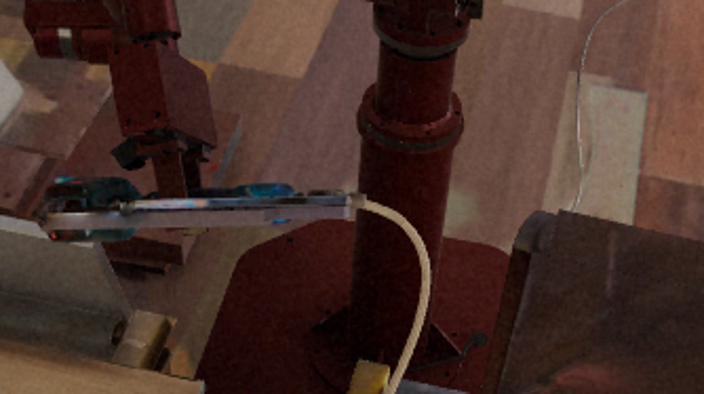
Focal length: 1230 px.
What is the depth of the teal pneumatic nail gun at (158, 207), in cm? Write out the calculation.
Real span: about 27.3 cm
Opposite edges: (34, 212), (366, 199)
Span in pixels = sqrt((366 - 34)^2 + (212 - 199)^2) = 332 px
Depth = focal length * real span / span in pixels = 1230 * 27.3 / 332 = 101.1 cm
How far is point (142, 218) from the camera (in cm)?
97.2
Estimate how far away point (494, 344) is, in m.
1.259
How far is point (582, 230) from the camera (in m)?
1.189
